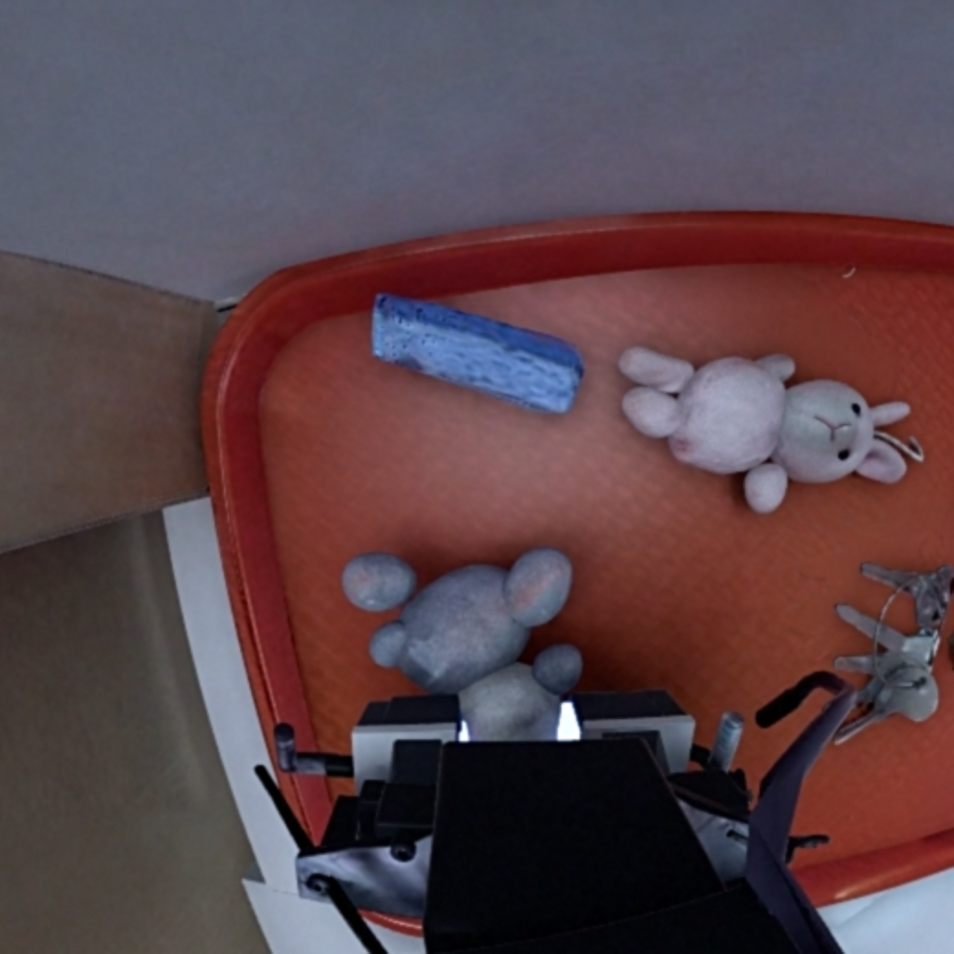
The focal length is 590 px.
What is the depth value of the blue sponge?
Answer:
6.6 inches
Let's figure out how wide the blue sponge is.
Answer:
0.9 inches
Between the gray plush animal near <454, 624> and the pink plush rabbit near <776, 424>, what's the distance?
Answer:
4.6 inches
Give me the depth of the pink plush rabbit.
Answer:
6.6 inches
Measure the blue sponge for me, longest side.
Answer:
2.6 inches
